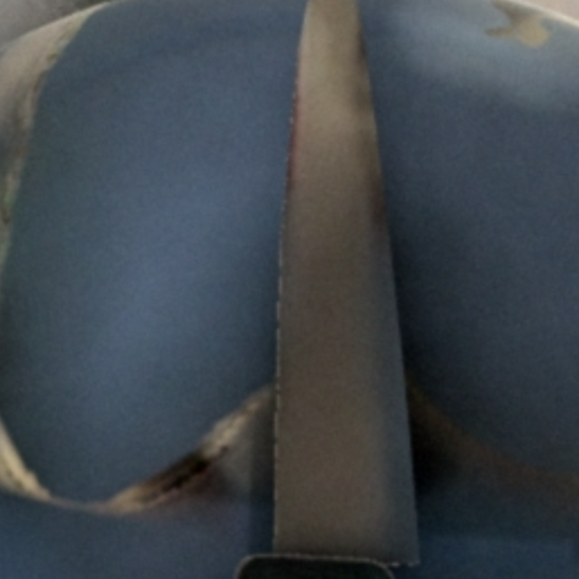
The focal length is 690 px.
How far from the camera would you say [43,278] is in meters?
0.230

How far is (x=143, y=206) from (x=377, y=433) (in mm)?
131

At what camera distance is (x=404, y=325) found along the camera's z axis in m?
0.215

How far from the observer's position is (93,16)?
33.5 cm

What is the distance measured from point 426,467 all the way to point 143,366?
90 millimetres

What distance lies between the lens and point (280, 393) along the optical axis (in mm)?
169

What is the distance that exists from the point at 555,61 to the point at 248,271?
181 mm

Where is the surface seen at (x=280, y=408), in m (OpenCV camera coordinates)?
(-0.002, 0.029, 0.167)

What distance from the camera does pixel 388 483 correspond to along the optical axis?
155mm

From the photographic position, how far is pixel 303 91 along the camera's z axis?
232mm

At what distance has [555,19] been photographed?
1.062 feet

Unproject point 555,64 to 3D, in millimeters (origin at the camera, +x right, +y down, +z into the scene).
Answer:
(124, -102, 291)

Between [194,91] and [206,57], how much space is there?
2.6cm

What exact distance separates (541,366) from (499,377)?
0.048ft

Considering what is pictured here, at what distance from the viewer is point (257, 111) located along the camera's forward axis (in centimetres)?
27.8

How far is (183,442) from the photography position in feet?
0.639

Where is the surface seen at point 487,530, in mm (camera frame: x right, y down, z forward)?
(53, 67, 175)
